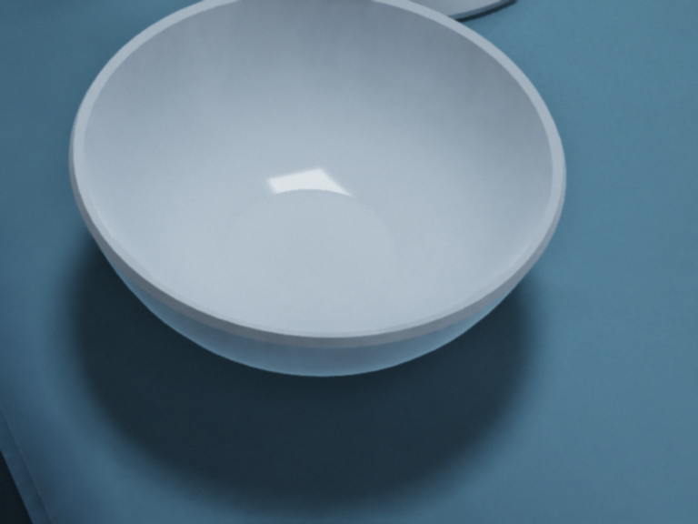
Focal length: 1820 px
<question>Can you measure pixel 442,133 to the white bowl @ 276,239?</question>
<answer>About 44 mm apart.</answer>
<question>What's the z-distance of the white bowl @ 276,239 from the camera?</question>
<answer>That's 391 mm.</answer>
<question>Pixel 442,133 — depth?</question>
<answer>I'd estimate 399 mm.</answer>
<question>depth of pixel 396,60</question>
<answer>Roughly 401 mm.</answer>
